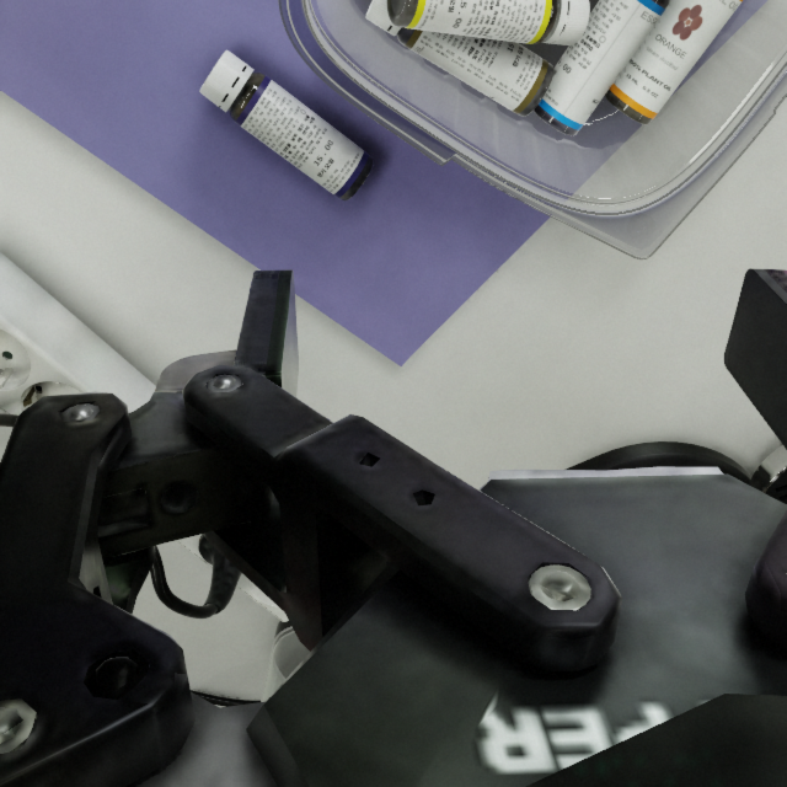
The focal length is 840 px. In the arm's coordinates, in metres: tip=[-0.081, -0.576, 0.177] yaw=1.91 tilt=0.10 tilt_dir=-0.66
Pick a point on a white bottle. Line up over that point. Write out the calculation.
White bottle: pixel (332, 160)
Going straight down, the gripper lands at: (470, 48)
Error right in the picture ≈ -0.056 m
Error up in the picture ≈ -0.048 m
Picture right, in the arm's axes = (cos(yaw), sin(yaw)) = (cos(1.91), sin(1.91)) = (-0.333, 0.943)
Picture up, in the arm's axes = (-sin(yaw), cos(yaw)) = (-0.943, -0.333)
Move = error right * picture right + error up * picture up = -0.056 * (-0.333, 0.943) + (-0.048) * (-0.943, -0.333) = (0.064, -0.037) m
Goal = tip + move = (-0.081, -0.576) + (0.064, -0.037) = (-0.017, -0.613) m
Length of the move = sqrt(0.064^2 + (-0.037)^2) = 0.074 m
Lined up before moving (within 0.02 m)? 0.074 >= 0.02, so no
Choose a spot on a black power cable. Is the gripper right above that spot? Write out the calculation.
Black power cable: pixel (155, 576)
Going straight down, the gripper lands at: (470, 48)
Error right in the picture ≈ -0.134 m
Error up in the picture ≈ -0.214 m
Picture right, in the arm's axes = (cos(yaw), sin(yaw)) = (cos(1.91), sin(1.91)) = (-0.333, 0.943)
Picture up, in the arm's axes = (-sin(yaw), cos(yaw)) = (-0.943, -0.333)
Move = error right * picture right + error up * picture up = -0.134 * (-0.333, 0.943) + (-0.214) * (-0.943, -0.333) = (0.246, -0.055) m
Goal = tip + move = (-0.081, -0.576) + (0.246, -0.055) = (0.165, -0.631) m
Length of the move = sqrt(0.246^2 + (-0.055)^2) = 0.252 m
Lined up (within 0.02 m)? 0.252 >= 0.02, so no
